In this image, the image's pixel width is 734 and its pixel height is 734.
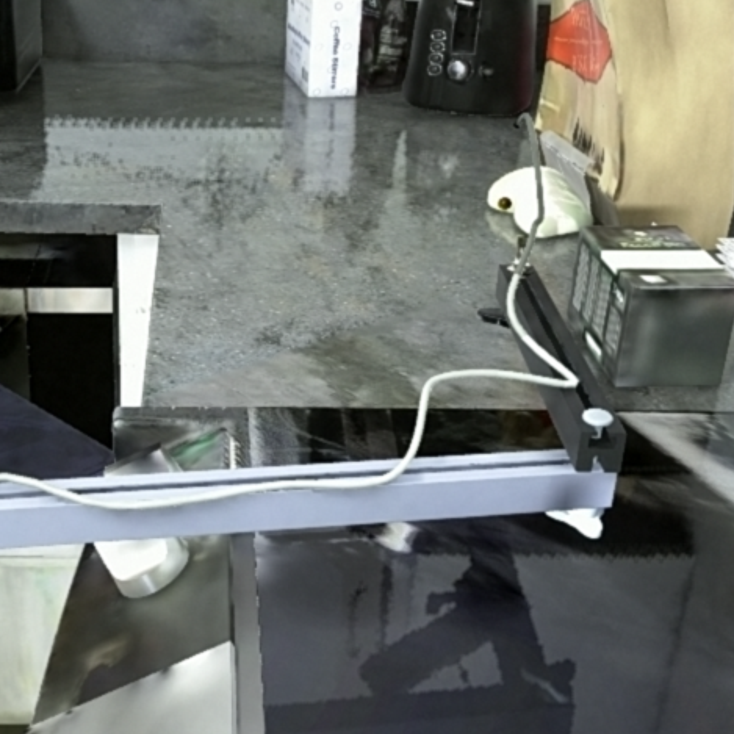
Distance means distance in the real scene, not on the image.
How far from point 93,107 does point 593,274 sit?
0.842 m

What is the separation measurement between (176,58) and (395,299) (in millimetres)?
901

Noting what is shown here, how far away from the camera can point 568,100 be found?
140.3 cm

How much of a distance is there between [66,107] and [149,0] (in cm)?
29.8

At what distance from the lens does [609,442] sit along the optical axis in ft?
2.298

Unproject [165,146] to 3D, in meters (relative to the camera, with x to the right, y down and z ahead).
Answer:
(-0.243, -0.266, 1.505)

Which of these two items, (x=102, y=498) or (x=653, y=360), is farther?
(x=653, y=360)

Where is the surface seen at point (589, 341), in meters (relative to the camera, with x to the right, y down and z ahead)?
(0.185, -0.021, 1.070)

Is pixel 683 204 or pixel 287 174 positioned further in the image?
pixel 287 174

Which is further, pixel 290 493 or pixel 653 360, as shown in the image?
pixel 653 360

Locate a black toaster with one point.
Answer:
(476,8)

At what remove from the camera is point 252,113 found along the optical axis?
5.425ft

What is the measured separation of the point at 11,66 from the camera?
162.9cm

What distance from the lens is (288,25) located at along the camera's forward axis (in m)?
1.820

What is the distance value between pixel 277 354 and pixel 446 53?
775mm

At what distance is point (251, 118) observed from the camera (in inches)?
64.31

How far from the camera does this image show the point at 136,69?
1826mm

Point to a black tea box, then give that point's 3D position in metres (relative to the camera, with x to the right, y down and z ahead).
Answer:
[631,285], at (0.201, -0.062, 0.978)

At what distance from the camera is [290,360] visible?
1.018 meters
